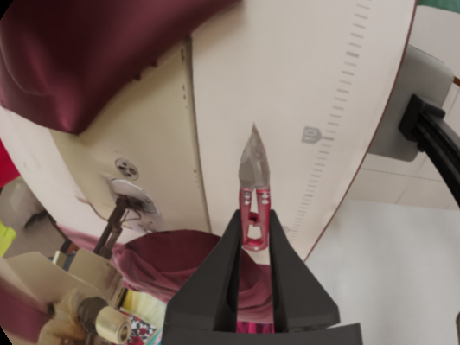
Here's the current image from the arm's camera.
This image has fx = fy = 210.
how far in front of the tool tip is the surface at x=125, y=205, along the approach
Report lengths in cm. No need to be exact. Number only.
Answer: 3
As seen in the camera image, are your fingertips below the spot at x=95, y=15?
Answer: yes
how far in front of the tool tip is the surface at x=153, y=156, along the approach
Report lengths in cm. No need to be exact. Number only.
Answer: 3
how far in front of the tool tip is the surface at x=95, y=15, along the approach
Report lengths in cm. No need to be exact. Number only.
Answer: 2
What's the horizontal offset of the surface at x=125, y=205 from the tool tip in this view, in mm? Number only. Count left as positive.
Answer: +137
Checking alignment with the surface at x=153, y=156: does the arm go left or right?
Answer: left
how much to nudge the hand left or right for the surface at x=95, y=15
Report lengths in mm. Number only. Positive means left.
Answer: +85
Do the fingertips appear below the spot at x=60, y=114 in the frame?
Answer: yes
